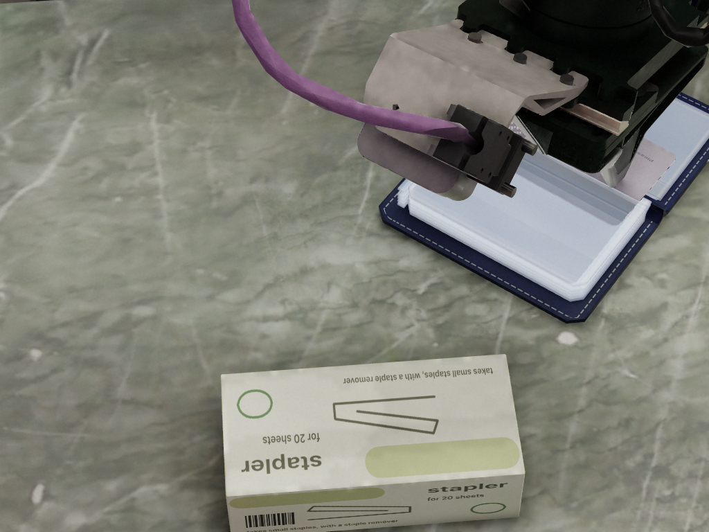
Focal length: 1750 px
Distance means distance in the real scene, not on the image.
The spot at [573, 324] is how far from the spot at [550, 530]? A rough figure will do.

I'd say 4 in.

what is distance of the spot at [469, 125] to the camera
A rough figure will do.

Roughly 23 in from the viewpoint.

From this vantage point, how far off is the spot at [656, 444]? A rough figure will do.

Its depth is about 28 in.

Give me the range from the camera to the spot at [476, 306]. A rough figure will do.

It's about 30 in away.

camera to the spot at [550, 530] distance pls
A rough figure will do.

Around 27 in.

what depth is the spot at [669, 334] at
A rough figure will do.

It's about 29 in away.

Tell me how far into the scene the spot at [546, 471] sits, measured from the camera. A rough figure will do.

28 in or so.

